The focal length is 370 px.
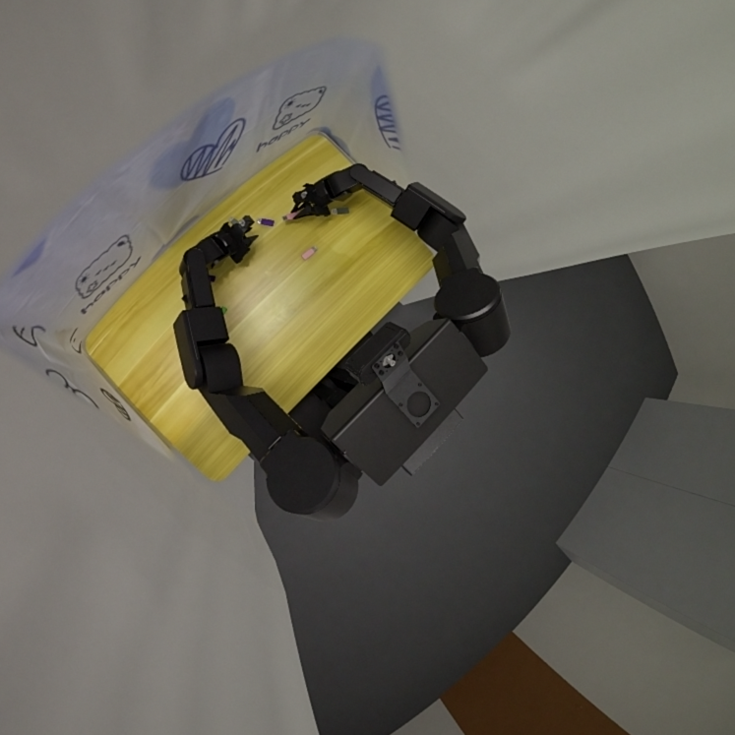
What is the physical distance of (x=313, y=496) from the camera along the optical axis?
49.7 centimetres

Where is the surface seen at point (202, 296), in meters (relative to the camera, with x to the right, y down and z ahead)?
(-0.363, -0.155, 0.738)

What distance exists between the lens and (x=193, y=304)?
0.730 metres

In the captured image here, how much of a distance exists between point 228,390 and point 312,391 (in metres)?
0.815

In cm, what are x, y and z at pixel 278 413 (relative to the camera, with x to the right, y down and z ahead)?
(-15.4, 8.0, 62.1)

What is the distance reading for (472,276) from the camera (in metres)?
0.619

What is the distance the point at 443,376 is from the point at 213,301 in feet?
1.715

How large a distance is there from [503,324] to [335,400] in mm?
683

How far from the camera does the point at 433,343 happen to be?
1.808 feet

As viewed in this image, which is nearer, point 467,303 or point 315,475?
point 315,475

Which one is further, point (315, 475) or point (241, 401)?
point (241, 401)

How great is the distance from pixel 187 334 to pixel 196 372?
83 millimetres

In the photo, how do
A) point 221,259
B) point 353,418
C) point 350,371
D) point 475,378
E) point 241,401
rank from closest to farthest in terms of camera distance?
1. point 350,371
2. point 353,418
3. point 475,378
4. point 241,401
5. point 221,259

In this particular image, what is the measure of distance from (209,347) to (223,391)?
101mm

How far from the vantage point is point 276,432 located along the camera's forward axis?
0.579 metres

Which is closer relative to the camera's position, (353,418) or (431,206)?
(353,418)

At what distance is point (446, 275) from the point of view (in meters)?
0.688

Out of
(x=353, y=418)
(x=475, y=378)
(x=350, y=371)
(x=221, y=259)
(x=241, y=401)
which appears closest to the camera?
(x=350, y=371)

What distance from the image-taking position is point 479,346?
2.010 ft

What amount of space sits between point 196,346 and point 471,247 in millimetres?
631

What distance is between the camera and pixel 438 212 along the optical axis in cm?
83.2

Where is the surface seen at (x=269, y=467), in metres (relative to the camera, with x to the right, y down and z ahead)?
(-0.152, 0.155, 0.538)

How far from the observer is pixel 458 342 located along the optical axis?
564mm
